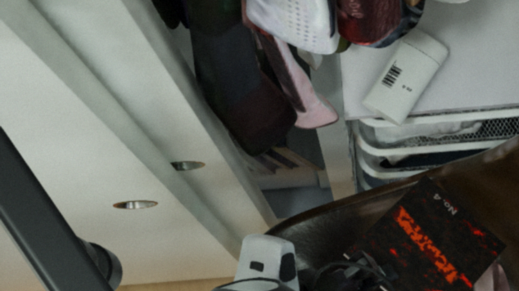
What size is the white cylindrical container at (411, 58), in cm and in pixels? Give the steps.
Real span: about 11.6 cm
Edge pixels: (379, 115), (431, 36)
Apparent span = sqrt((431 - 379)^2 + (115 - 36)^2) = 95 px
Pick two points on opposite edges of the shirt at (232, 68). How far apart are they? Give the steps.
Real span: about 7.0 cm
Edge pixels: (197, 85), (256, 58)
Apparent span = sqrt((256 - 197)^2 + (85 - 58)^2) = 65 px
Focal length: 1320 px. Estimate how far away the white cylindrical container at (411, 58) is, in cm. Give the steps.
Depth = focal length * real span / apparent span = 1320 * 11.6 / 95 = 161.2 cm
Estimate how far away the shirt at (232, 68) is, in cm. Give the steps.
Depth = focal length * real span / apparent span = 1320 * 7.0 / 65 = 142.2 cm
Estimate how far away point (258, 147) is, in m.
1.532
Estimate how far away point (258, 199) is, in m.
2.057
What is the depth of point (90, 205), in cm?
161.5
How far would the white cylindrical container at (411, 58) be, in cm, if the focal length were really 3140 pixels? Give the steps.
Depth = focal length * real span / apparent span = 3140 * 11.6 / 95 = 383.4 cm
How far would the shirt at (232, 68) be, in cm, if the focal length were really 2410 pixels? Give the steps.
Depth = focal length * real span / apparent span = 2410 * 7.0 / 65 = 259.5 cm
